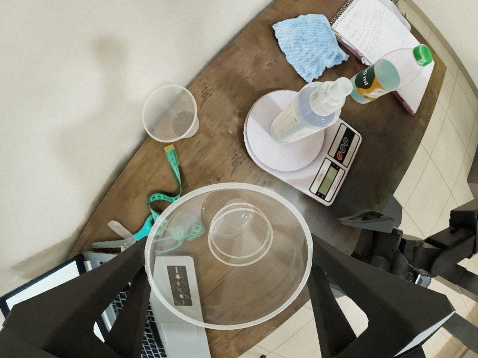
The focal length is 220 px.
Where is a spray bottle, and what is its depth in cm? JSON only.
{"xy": [297, 117], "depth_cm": 21.3}
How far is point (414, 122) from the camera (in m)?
0.393
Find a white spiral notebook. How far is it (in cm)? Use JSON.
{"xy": [364, 35], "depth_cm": 37.1}
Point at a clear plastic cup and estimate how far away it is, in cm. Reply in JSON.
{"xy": [213, 245], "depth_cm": 18.2}
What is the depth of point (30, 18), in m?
0.087
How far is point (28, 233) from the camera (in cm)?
23.8
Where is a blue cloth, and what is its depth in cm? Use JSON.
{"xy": [305, 49], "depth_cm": 38.0}
